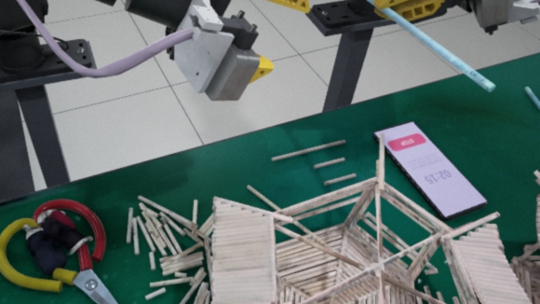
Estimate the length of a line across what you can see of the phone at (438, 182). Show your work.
Actual size ≈ 16.4 cm
Edges: (386, 127), (468, 214)
Size in the image = √((468 - 386)² + (214 - 127)²) = 120 px
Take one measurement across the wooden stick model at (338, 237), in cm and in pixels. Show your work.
Actual size ≈ 27.2 cm
Edges: (212, 237), (499, 237)
Size in the image = 499 - 212 = 287 px
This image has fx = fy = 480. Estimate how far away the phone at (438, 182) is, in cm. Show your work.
Distance from the camera = focal length · actual size / size in the image = 480 · 16.4 / 120 = 65.6 cm
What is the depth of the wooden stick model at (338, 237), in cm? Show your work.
Distance from the camera = focal length · actual size / size in the image = 480 · 27.2 / 287 = 45.5 cm
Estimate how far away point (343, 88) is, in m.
1.045
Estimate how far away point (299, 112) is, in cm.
185.3
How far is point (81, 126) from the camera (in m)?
1.715
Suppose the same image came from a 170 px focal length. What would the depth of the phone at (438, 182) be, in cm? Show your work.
Distance from the camera = focal length · actual size / size in the image = 170 · 16.4 / 120 = 23.2 cm
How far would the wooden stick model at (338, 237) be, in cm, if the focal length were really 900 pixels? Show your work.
Distance from the camera = focal length · actual size / size in the image = 900 · 27.2 / 287 = 85.3 cm
